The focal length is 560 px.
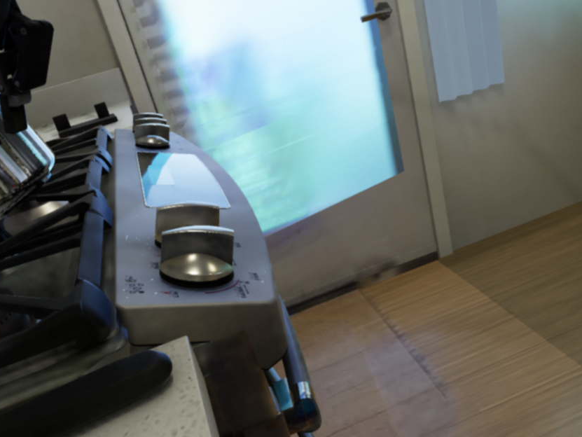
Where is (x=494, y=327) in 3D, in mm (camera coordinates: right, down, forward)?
(624, 335, 1712)

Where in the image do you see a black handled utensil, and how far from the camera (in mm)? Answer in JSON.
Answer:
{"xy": [55, 412], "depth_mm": 290}

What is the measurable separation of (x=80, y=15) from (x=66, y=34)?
6.5 centimetres

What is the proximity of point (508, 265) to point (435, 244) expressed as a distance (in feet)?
0.903

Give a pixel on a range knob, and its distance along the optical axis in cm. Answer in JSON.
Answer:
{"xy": [196, 267], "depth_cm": 38.7}

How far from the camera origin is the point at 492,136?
208.6 cm

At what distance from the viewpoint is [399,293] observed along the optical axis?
2.013 m

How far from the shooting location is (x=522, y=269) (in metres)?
1.952

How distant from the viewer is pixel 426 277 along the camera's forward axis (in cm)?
206.2

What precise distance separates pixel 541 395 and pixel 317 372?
635 mm

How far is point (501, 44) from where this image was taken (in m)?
1.984

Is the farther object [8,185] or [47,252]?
[8,185]

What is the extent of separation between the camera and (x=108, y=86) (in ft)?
5.395

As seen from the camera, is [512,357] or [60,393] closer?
[60,393]

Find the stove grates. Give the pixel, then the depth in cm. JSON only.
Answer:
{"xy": [88, 323], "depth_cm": 33.8}

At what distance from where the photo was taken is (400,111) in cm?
194.5

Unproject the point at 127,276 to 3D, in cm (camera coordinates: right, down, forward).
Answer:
(-11.7, 4.1, 39.8)

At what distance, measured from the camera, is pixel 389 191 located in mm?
2028

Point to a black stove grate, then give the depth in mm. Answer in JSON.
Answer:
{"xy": [99, 133], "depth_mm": 953}

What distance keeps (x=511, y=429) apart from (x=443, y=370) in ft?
0.909

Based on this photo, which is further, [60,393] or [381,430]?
[381,430]
